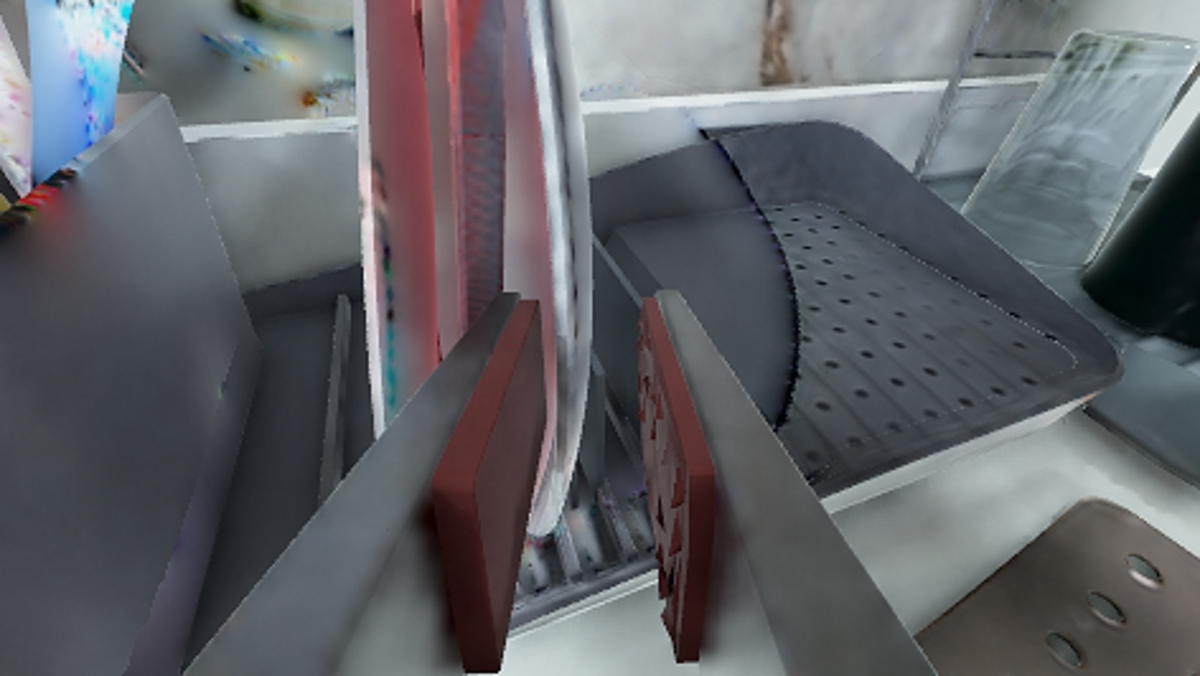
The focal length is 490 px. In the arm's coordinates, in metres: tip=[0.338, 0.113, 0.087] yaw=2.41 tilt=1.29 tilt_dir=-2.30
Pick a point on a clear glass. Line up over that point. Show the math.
Clear glass: pixel (1109, 95)
Spot straight below the gripper: (592, 658)
Offset right in the image ≈ 0.291 m
Offset up in the image ≈ 0.236 m
Image right, in the arm's axes = (cos(yaw), sin(yaw)) = (cos(2.41), sin(2.41)) = (-0.744, 0.668)
Image up, in the arm's axes = (-sin(yaw), cos(yaw)) = (-0.668, -0.744)
Move = offset right × image right + offset up × image up = 0.291 × (-0.744, 0.668) + 0.236 × (-0.668, -0.744) = (-0.374, 0.019) m
New position = tip + move = (0.338, 0.113) + (-0.374, 0.019) = (-0.036, 0.132) m
Distance to move = √((-0.374)² + 0.019²) = 0.374 m
Lined up before moving (within 0.02 m)? 0.374 ≥ 0.02, so no
